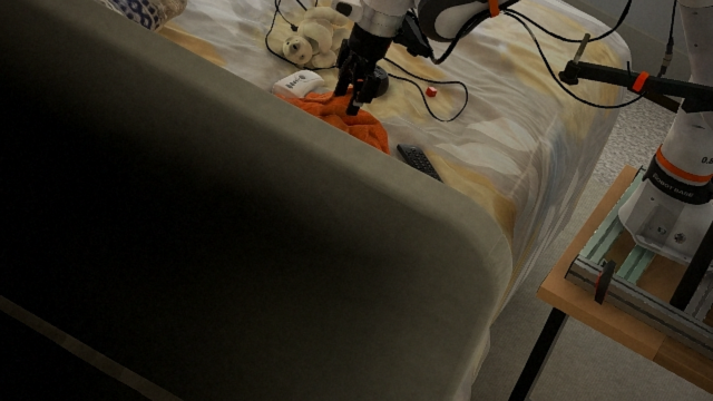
<question>Looking at this photo, what's the depth of point column 553, row 111 (centimeters)? Reply in plain English.</question>
<answer>The camera is separated from point column 553, row 111 by 506 cm.</answer>
<question>Measure how far point column 306, row 59 and the cream plush toy seen at column 322, row 43 are from each other. (Unit: centimeters) Reply in plain English.</question>
<answer>distance from point column 306, row 59 to the cream plush toy seen at column 322, row 43 is roughly 4 cm</answer>
<question>Please tell me the depth of the cream plush toy seen at column 322, row 43 as seen from the camera. (Unit: centimeters) Reply in plain English.</question>
<answer>Along the camera's viewing axis, the cream plush toy seen at column 322, row 43 is 478 cm out.</answer>
<question>Can you tell how far point column 227, row 391 is from the camera (centimeters)? Reply in plain English.</question>
<answer>The camera sees point column 227, row 391 at a depth of 370 cm.</answer>
<question>Distance of point column 227, row 391 relative to point column 564, row 333 (centimeters)? Reply in plain English.</question>
<answer>Going straight from point column 564, row 333 to point column 227, row 391 covers 201 cm.</answer>
<question>Along the viewing direction, how far away is point column 284, row 280 (centimeters)? Reply in plain English.</question>
<answer>The z-distance from the camera to point column 284, row 280 is 348 cm.</answer>
<question>Camera-wise, point column 564, row 333 or point column 235, row 101, which is closer? Reply in plain English.</question>
<answer>Of the two, point column 564, row 333 and point column 235, row 101, the one nearest the camera is point column 235, row 101.</answer>
